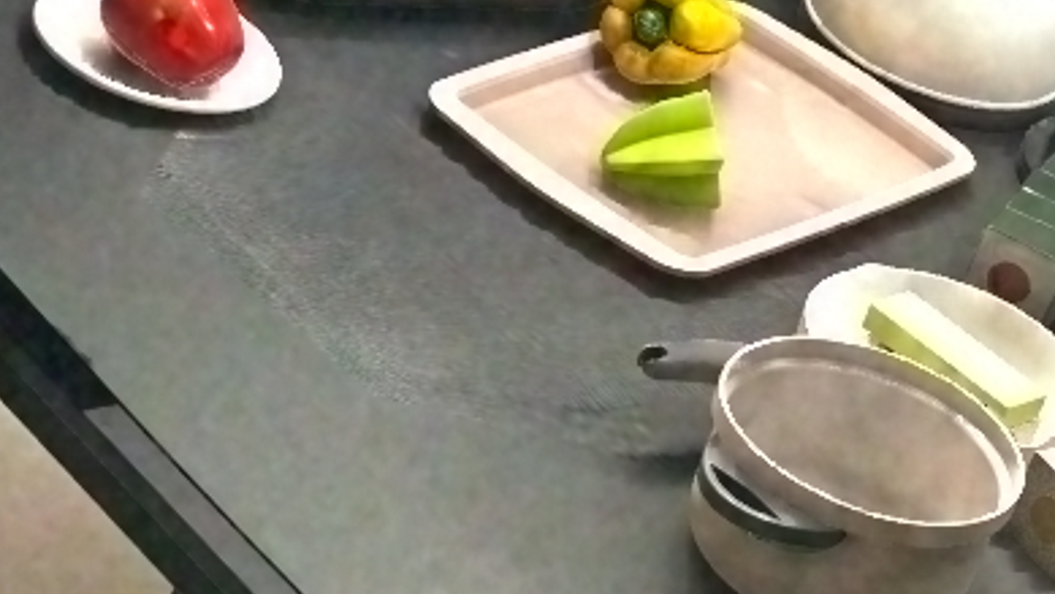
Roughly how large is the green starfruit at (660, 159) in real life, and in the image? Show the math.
Real size: about 4.9 cm
Edge pixels: (605, 172), (721, 147)
Size in pixels = sqrt((721 - 605)^2 + (172 - 147)^2) = 119 px
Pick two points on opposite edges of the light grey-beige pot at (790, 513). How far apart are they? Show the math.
Real size: about 10.6 cm
Edge pixels: (713, 422), (981, 556)
Size in pixels = sqrt((981 - 713)^2 + (556 - 422)^2) = 300 px
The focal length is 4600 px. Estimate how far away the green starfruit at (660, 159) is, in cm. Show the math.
Distance = focal length * real size / size in pixels = 4600 * 4.9 / 119 = 189.4 cm
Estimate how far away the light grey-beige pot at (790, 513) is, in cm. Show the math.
Distance = focal length * real size / size in pixels = 4600 * 10.6 / 300 = 162.5 cm
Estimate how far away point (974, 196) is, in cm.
195.1
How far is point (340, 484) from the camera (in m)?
1.615
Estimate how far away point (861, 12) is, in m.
1.990
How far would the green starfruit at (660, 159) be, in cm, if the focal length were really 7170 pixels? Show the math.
Distance = focal length * real size / size in pixels = 7170 * 4.9 / 119 = 295.2 cm
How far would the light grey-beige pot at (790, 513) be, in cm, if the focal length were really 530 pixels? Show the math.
Distance = focal length * real size / size in pixels = 530 * 10.6 / 300 = 18.7 cm
